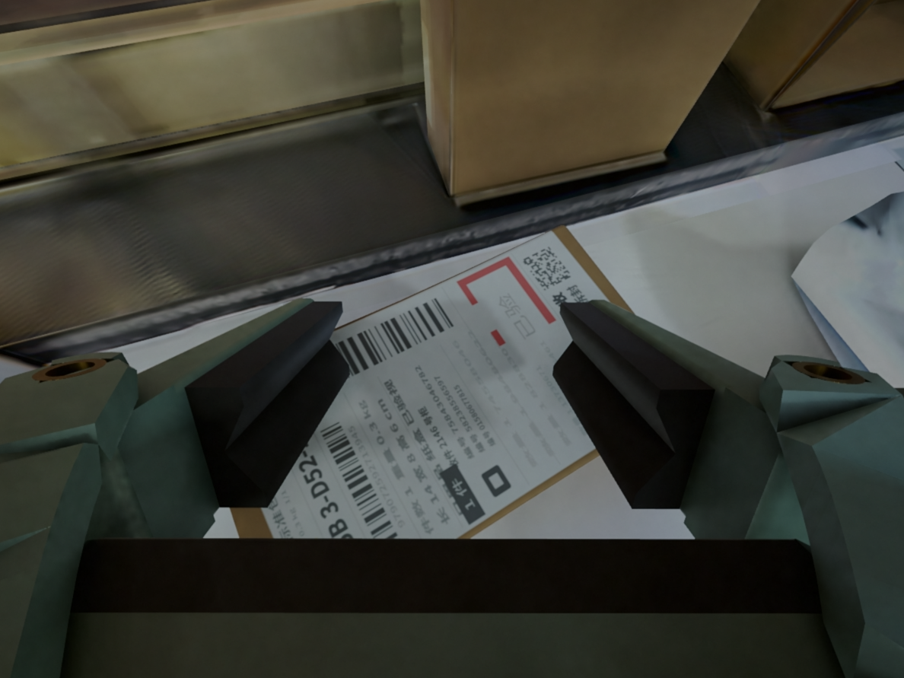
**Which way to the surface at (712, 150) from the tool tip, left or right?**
right

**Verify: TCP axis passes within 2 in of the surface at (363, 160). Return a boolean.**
false

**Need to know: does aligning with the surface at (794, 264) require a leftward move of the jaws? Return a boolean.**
false

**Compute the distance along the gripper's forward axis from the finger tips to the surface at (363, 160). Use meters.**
0.205 m

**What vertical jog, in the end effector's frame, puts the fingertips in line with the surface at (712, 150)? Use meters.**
up by 0.075 m

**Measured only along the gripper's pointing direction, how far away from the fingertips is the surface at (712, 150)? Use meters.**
0.218 m

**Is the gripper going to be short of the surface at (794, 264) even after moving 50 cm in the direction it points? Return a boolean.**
false

